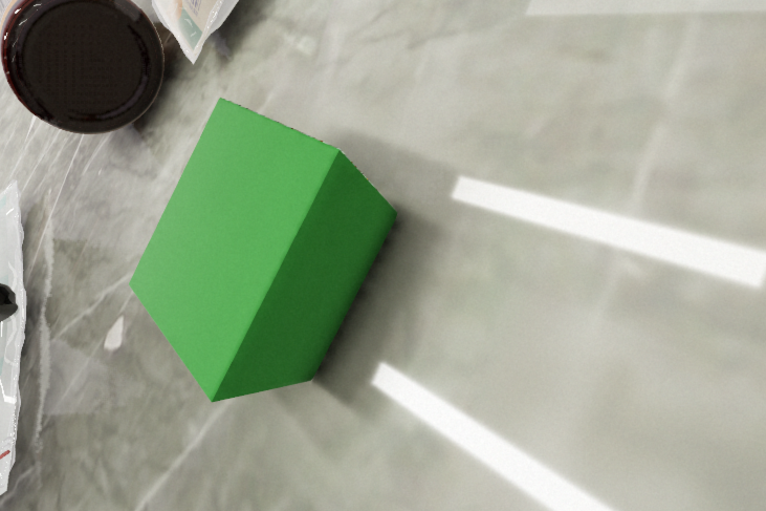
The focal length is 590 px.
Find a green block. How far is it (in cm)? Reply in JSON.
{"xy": [224, 282], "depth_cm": 8.9}
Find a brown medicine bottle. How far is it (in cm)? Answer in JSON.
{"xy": [93, 87], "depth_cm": 17.4}
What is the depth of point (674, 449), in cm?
6.0
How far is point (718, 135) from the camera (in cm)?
6.6
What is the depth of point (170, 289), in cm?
10.0
